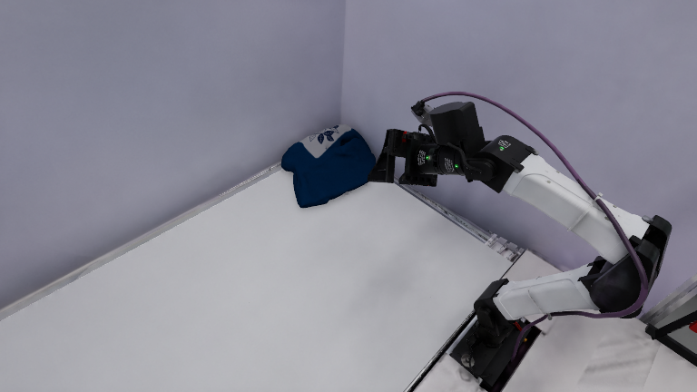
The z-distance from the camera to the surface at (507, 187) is 0.58 metres.
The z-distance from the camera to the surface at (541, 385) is 0.77 metres.
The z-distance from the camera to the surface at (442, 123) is 0.61 metres.
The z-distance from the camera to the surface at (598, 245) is 0.52 metres.
